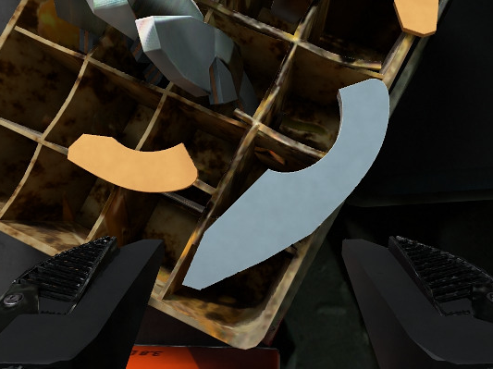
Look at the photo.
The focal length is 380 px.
Question: The gripper should point straight at the spot at pixel (442, 65). How far must it move in each in-plane direction? Use cm. Answer in JSON. Count right and down as positive.
Answer: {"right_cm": 24, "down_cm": -7}

Question: In this wrist-cam shot, is the spot at pixel (202, 138) right of the fingers? Answer in JSON.
Answer: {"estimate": false}

Question: How far should the fingers shift up or down, in the wrist frame, to be in line with the spot at pixel (35, 262)? Use cm. Answer in JSON. Count down as positive.
Answer: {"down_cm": 13}

Question: Say whether the spot at pixel (35, 262) is left of the gripper. Answer in JSON.
Answer: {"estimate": true}

